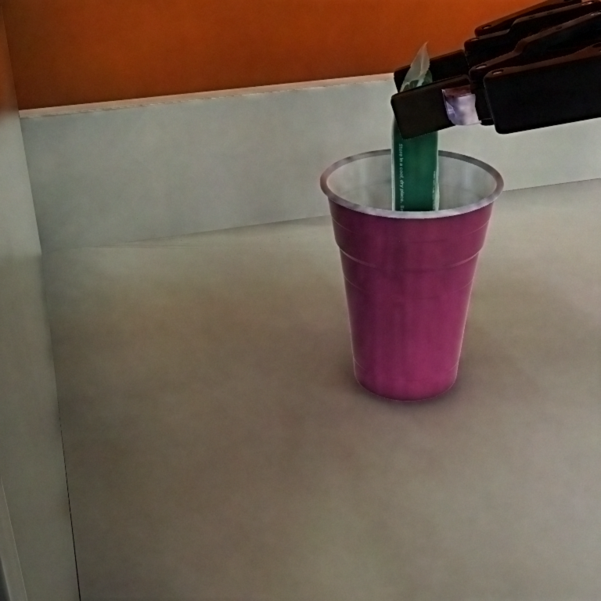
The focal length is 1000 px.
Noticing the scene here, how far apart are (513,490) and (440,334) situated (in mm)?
91

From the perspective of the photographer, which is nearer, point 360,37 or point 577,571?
point 577,571

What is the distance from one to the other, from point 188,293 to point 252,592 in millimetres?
281

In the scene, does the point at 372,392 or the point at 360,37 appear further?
the point at 360,37

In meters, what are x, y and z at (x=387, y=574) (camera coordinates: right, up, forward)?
(0.037, -0.118, 0.427)

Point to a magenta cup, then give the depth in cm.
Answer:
(432, 287), 50.3 cm

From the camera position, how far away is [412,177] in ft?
1.61

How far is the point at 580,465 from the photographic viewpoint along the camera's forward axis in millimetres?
491

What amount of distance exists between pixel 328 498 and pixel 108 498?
0.10 metres

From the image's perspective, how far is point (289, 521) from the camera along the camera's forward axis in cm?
45.9

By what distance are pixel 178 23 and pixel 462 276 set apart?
0.31 metres

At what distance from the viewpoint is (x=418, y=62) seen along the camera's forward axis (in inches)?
19.81

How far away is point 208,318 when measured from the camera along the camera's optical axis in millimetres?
633

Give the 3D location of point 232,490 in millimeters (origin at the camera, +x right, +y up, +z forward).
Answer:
(-33, -91, 480)

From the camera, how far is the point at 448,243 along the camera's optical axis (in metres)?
0.49

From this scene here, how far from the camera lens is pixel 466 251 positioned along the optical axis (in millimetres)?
498

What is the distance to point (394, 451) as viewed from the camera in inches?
19.84

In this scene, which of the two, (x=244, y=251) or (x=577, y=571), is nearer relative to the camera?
(x=577, y=571)
